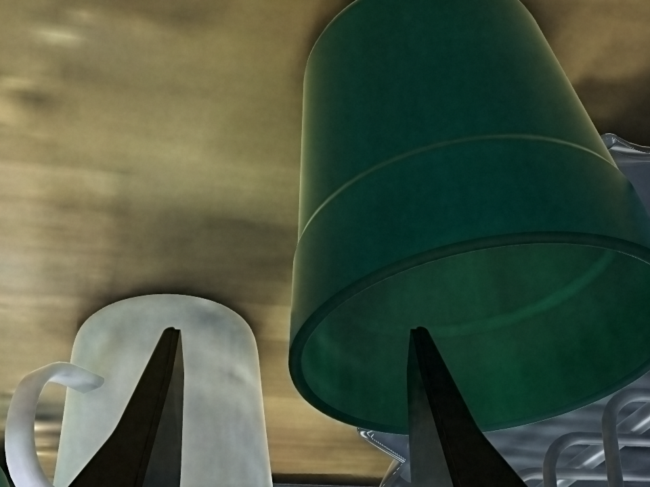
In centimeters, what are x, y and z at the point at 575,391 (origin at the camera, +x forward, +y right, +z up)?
(19.1, 5.4, -3.2)

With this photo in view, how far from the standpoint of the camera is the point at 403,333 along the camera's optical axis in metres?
0.205

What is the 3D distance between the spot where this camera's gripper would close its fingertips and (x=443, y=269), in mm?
62

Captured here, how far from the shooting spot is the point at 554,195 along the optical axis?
0.472 ft

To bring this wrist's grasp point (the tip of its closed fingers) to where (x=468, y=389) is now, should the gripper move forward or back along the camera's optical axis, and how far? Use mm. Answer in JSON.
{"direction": "forward", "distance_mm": 35}

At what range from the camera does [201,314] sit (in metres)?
0.284

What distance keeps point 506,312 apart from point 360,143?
65mm

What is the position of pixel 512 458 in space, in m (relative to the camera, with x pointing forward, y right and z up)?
(0.376, 0.080, -0.092)

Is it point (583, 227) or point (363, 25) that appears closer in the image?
point (583, 227)

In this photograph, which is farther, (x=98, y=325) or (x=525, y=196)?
(x=98, y=325)

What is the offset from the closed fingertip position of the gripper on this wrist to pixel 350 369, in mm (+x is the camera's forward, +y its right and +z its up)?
(27, 11, -7)

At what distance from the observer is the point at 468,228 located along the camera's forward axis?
13.9 centimetres

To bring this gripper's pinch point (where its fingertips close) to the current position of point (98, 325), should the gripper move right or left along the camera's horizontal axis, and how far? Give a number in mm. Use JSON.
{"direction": "left", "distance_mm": 69}

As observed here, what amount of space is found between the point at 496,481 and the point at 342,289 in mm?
39

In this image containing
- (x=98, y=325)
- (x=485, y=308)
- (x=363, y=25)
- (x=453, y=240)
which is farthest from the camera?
(x=98, y=325)

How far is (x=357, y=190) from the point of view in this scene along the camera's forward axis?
156 mm

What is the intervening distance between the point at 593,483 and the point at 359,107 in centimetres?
29.5

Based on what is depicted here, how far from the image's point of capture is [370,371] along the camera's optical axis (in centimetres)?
19.6

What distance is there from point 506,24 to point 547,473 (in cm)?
15.0

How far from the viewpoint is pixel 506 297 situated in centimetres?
20.7

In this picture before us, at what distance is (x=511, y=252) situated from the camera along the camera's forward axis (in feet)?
0.692

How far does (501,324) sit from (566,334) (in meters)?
0.016

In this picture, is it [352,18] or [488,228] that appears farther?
[352,18]

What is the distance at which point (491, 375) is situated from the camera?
0.660 feet

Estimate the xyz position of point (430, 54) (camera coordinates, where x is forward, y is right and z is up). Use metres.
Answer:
(0.171, 0.021, 0.037)

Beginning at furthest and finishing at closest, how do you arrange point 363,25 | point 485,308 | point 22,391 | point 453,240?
1. point 22,391
2. point 485,308
3. point 363,25
4. point 453,240
